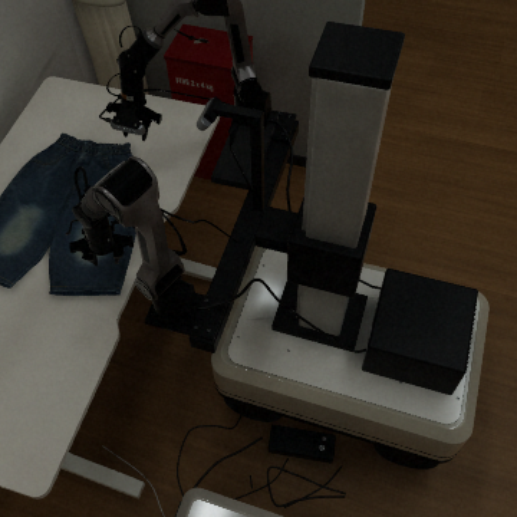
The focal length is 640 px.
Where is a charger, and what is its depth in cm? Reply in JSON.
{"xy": [325, 445], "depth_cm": 206.6}
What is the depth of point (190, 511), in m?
1.634
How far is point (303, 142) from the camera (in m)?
2.669
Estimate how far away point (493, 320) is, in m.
2.312
